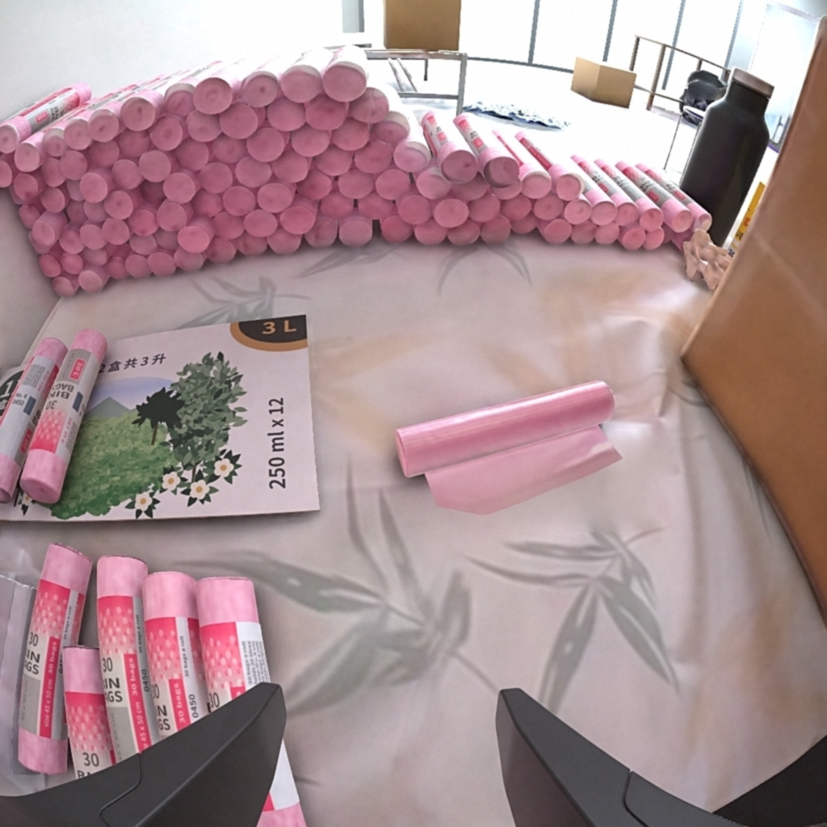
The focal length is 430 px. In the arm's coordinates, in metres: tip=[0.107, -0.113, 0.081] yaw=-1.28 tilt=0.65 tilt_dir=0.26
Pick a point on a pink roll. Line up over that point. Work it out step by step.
Pink roll: at (222, 647)
Spot straight below the gripper: (397, 692)
Error right in the picture ≈ -0.069 m
Error up in the picture ≈ 0.013 m
Picture right, in the arm's axes = (cos(yaw), sin(yaw)) = (cos(-1.28), sin(-1.28)) = (0.287, -0.958)
Picture up, in the arm's axes = (-sin(yaw), cos(yaw)) = (0.958, 0.287)
Move = error right × picture right + error up × picture up = -0.069 × (0.287, -0.958) + 0.013 × (0.958, 0.287) = (-0.007, 0.070) m
New position = tip + move = (0.107, -0.113) + (-0.007, 0.070) = (0.100, -0.043) m
Distance to move = √((-0.007)² + 0.070²) = 0.070 m
Lined up before moving (within 0.02 m)? 0.070 ≥ 0.02, so no
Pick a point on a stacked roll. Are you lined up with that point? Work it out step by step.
Stacked roll: at (234, 224)
Spot straight below the gripper: (397, 692)
Error right in the picture ≈ -0.138 m
Error up in the picture ≈ 0.306 m
Picture right, in the arm's axes = (cos(yaw), sin(yaw)) = (cos(-1.28), sin(-1.28)) = (0.287, -0.958)
Picture up, in the arm's axes = (-sin(yaw), cos(yaw)) = (0.958, 0.287)
Move = error right × picture right + error up × picture up = -0.138 × (0.287, -0.958) + 0.306 × (0.958, 0.287) = (0.254, 0.220) m
New position = tip + move = (0.107, -0.113) + (0.254, 0.220) = (0.361, 0.107) m
Distance to move = √(0.254² + 0.220²) = 0.336 m
Lined up (within 0.02 m)? 0.336 ≥ 0.02, so no
